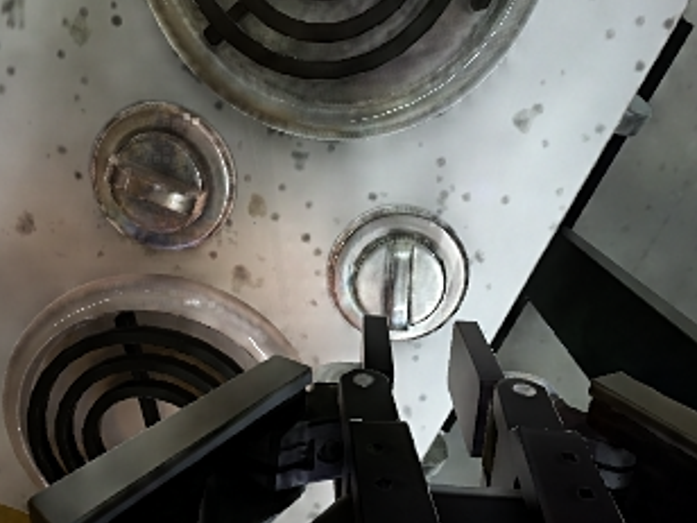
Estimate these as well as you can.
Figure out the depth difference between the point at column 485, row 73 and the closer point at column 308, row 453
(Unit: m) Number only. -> 0.075
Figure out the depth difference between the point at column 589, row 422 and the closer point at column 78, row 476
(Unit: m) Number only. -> 0.038
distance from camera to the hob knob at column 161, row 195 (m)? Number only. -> 0.198
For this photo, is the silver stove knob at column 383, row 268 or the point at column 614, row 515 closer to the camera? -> point at column 614, row 515
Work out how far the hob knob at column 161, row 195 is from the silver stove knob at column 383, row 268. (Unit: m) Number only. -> 0.082
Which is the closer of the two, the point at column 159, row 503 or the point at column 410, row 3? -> point at column 159, row 503
